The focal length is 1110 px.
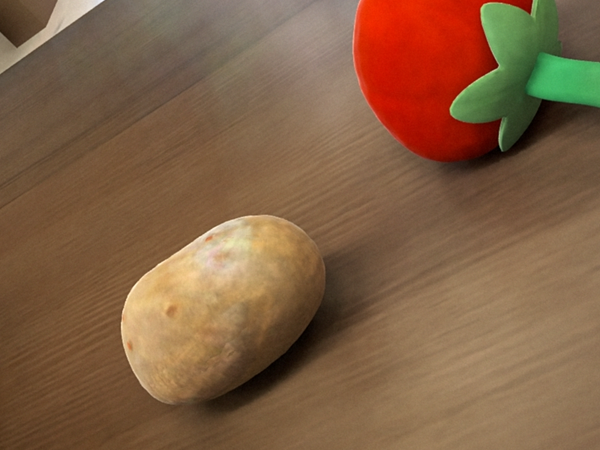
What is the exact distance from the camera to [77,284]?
1.272ft

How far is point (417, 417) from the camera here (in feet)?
0.779

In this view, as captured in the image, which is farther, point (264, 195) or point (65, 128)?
point (65, 128)

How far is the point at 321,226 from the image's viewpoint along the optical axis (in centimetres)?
31.3

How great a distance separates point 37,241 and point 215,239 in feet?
0.622

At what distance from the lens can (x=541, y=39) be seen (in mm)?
261

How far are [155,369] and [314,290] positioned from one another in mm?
43

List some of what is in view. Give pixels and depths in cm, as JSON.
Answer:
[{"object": "red tomato toy", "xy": [464, 53], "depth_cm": 25.8}, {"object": "toy potato", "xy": [178, 315], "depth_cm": 26.3}]

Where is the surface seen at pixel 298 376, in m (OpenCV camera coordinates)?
(0.000, 0.038, 0.273)

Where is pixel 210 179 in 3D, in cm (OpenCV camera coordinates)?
(-3.1, -1.6, 37.7)

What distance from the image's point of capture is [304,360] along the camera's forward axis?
27.6 cm

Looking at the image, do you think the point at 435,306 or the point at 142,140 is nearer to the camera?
the point at 435,306

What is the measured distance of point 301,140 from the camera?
0.354m

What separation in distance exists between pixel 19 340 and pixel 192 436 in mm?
125

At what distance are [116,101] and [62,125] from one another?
0.038 meters

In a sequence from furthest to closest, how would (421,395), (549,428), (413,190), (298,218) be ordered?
(298,218) → (413,190) → (421,395) → (549,428)

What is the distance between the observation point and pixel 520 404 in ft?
0.726

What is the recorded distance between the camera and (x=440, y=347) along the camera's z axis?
0.248 meters
